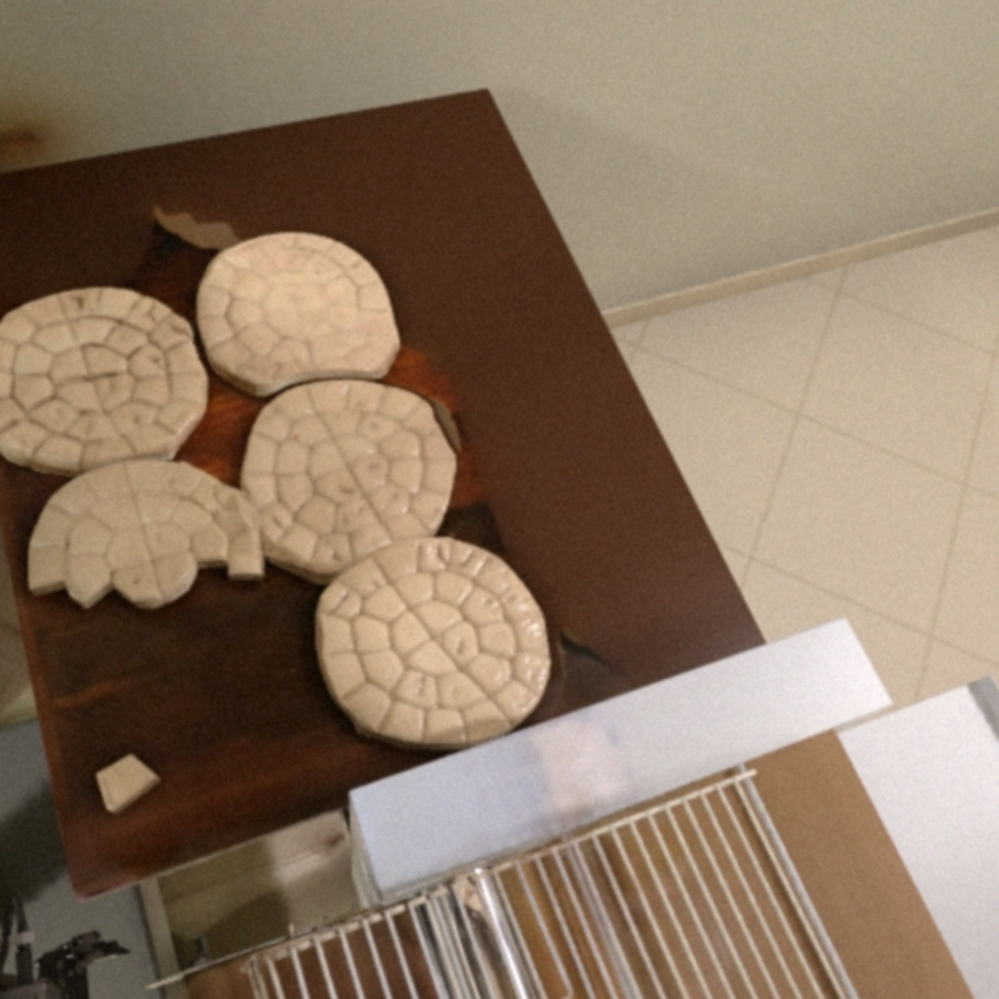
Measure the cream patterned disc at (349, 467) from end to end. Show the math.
Real size ≈ 25.4 cm
Opposite edges: (257, 510), (438, 427)
Size in the image = sqrt((438 - 257)^2 + (510 - 427)^2) = 199 px
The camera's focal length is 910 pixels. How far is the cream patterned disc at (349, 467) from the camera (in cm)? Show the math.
Depth = focal length * real size / size in the image = 910 * 25.4 / 199 = 116.2 cm
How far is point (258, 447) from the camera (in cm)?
113.6
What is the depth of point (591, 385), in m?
1.250
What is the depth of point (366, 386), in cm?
118.8
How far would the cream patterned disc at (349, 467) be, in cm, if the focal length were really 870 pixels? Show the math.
Depth = focal length * real size / size in the image = 870 * 25.4 / 199 = 111.0 cm
